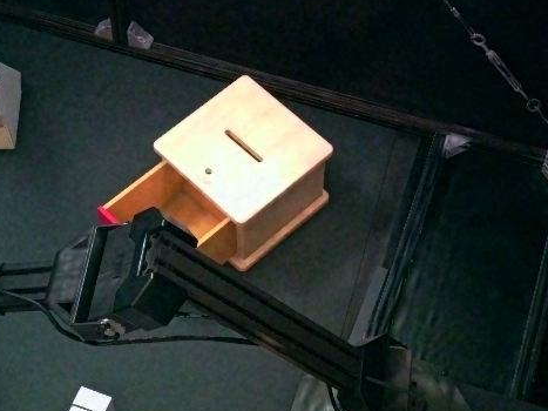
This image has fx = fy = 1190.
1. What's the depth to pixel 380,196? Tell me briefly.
About 146 cm.
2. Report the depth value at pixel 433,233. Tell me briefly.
It's 144 cm away.
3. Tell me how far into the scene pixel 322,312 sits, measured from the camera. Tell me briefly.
Maybe 137 cm.
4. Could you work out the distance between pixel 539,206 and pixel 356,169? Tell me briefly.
It's about 23 cm.
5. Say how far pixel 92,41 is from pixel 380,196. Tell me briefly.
The distance is about 44 cm.
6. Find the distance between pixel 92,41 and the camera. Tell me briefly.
Maybe 157 cm.
